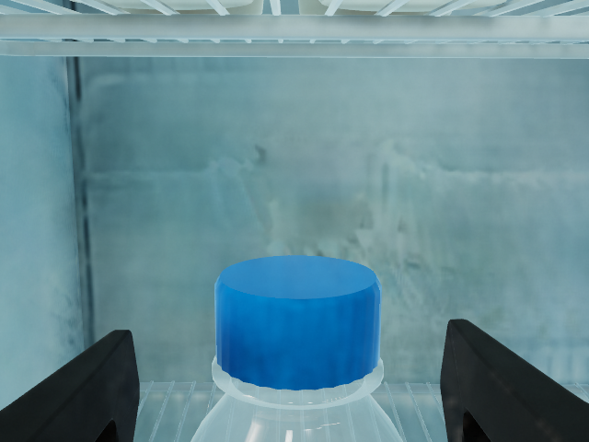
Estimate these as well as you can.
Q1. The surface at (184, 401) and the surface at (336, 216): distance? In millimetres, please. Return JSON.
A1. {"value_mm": 180}

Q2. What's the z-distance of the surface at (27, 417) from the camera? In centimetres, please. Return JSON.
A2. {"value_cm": 7.7}

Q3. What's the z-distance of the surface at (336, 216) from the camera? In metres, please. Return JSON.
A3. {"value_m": 0.482}

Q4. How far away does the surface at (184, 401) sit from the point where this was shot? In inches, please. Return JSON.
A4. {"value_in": 20.1}

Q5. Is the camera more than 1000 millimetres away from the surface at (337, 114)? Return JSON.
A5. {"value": false}

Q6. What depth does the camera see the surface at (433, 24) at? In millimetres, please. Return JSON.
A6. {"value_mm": 188}

